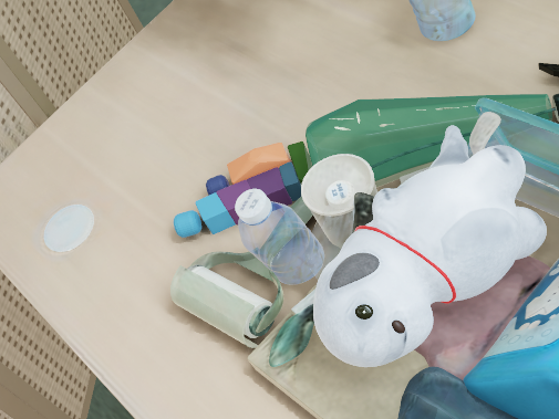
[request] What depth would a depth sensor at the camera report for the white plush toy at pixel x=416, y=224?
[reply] 76.0 cm.
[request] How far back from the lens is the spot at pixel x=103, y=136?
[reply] 117.1 cm.
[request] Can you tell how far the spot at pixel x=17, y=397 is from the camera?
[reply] 153.3 cm.
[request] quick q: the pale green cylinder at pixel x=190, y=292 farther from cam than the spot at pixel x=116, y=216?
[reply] No.
